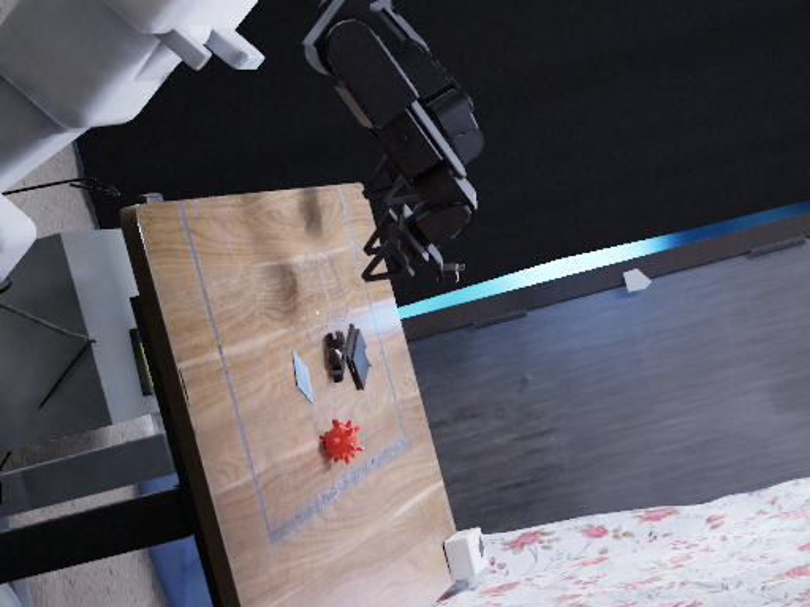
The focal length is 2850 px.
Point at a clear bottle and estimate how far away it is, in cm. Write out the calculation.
Position in the image: (320, 280)
Edges: (308, 254), (340, 335)
Size in pixels = √((340 − 308)² + (335 − 254)²) = 87 px
Actual size ≈ 14.4 cm
Depth = focal length × actual size ÷ size in pixels = 2850 × 14.4 ÷ 87 = 471.7 cm
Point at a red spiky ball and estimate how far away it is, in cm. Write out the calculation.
Position in the image: (342, 443)
Edges: (336, 418), (345, 462)
Size in pixels = √((345 − 336)² + (462 − 418)²) = 45 px
Actual size ≈ 7.0 cm
Depth = focal length × actual size ÷ size in pixels = 2850 × 7.0 ÷ 45 = 443.3 cm
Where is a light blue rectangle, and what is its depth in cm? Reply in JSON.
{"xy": [299, 372], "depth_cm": 437.2}
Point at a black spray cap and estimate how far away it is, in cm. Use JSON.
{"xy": [334, 345], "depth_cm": 457.5}
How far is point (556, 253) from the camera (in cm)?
630.4
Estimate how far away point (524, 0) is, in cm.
627.8
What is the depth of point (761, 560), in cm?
464.2
